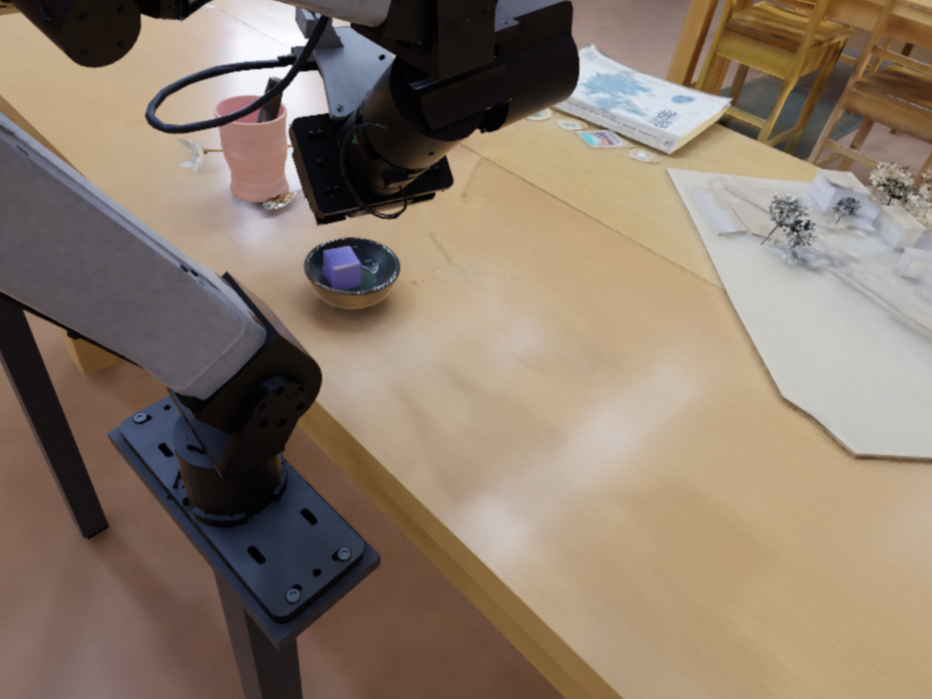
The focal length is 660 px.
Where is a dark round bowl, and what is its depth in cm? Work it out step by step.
Pixel: (380, 273)
Edges: (305, 273), (400, 273)
Apparent size = 400 - 305 = 95 px
Physical size ≈ 8.9 cm
Depth = focal length * physical size / apparent size = 660 * 8.9 / 95 = 61.8 cm
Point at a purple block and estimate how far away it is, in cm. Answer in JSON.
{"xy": [348, 276], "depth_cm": 63.0}
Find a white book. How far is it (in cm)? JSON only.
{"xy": [666, 103], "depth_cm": 107.3}
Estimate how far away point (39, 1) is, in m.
0.416
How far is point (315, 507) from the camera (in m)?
0.446
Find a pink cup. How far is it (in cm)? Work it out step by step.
Pixel: (254, 179)
Edges: (224, 158), (287, 150)
Apparent size = sqrt((287 - 224)^2 + (158 - 150)^2) = 64 px
Physical size ≈ 6.9 cm
Depth = focal length * physical size / apparent size = 660 * 6.9 / 64 = 71.2 cm
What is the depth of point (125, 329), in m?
0.304
